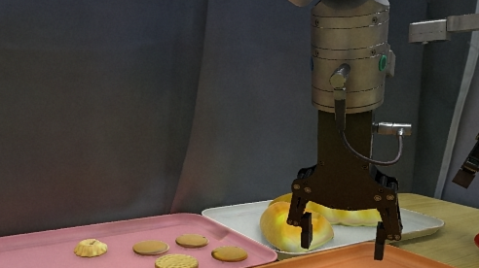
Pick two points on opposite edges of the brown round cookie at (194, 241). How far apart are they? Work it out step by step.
Real size ≈ 4.3 cm
Edge pixels: (175, 241), (209, 241)
Size in pixels = 209 - 175 = 34 px
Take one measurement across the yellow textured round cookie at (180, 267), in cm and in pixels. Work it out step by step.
Real size ≈ 4.7 cm
Edge pixels: (154, 267), (198, 267)
Size in pixels = 198 - 154 = 44 px
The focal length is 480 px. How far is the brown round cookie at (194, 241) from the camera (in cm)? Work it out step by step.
Distance = focal length · real size / size in pixels = 480 · 4.3 / 34 = 60.7 cm
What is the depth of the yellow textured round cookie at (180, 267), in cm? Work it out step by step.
Distance = focal length · real size / size in pixels = 480 · 4.7 / 44 = 51.3 cm
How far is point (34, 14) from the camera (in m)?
0.561
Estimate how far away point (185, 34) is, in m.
0.684
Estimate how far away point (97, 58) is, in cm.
62.3
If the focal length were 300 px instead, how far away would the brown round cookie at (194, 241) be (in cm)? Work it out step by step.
Distance = focal length · real size / size in pixels = 300 · 4.3 / 34 = 37.9 cm
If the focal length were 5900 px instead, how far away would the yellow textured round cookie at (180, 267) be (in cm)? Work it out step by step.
Distance = focal length · real size / size in pixels = 5900 · 4.7 / 44 = 630.2 cm
